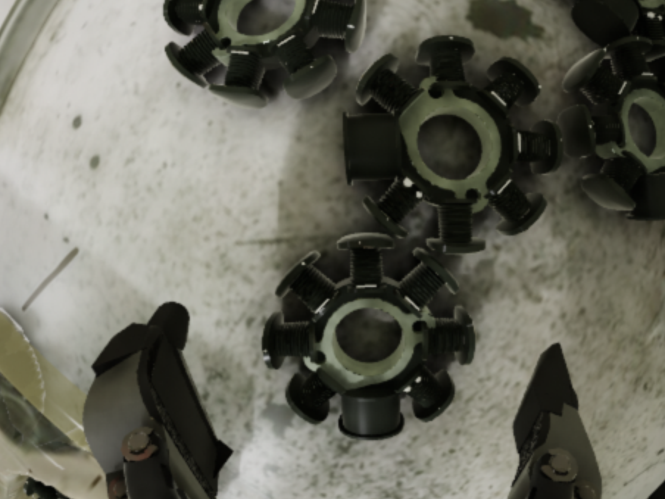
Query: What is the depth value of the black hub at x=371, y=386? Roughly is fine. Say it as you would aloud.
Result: Sixteen centimetres.
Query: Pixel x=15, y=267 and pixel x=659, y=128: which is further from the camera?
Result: Pixel x=15, y=267.
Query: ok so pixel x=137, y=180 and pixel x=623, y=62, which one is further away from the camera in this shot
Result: Pixel x=137, y=180.
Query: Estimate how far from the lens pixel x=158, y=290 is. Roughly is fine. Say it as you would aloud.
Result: Eighteen centimetres.
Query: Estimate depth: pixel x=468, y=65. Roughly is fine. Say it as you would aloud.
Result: Sixteen centimetres.
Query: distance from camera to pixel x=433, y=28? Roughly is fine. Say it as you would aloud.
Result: Sixteen centimetres.
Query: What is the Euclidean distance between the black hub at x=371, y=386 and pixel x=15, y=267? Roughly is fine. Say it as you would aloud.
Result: Twenty-two centimetres.
